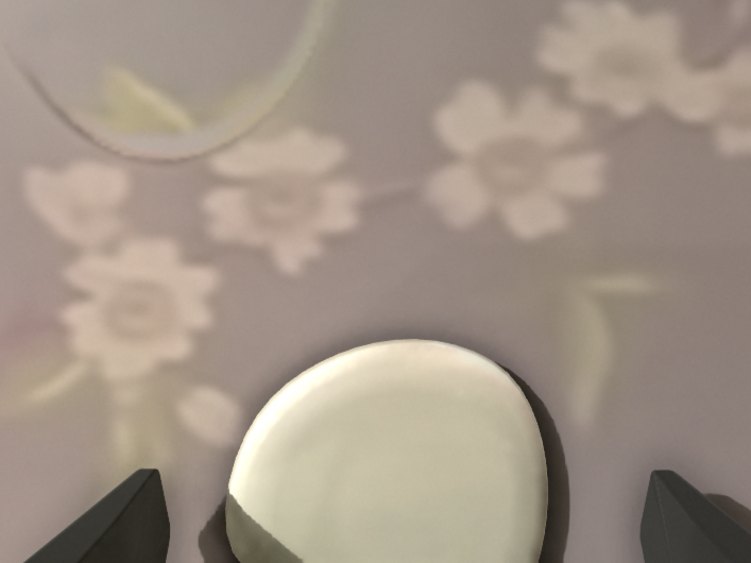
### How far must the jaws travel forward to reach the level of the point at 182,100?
3.8 centimetres ahead.

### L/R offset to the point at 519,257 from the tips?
Roughly 1.9 centimetres to the right.

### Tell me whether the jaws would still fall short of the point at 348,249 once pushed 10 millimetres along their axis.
Yes

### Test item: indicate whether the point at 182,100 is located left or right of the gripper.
Easy: left.

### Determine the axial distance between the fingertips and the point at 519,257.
2.6 centimetres or so.

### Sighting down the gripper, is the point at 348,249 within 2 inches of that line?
Yes

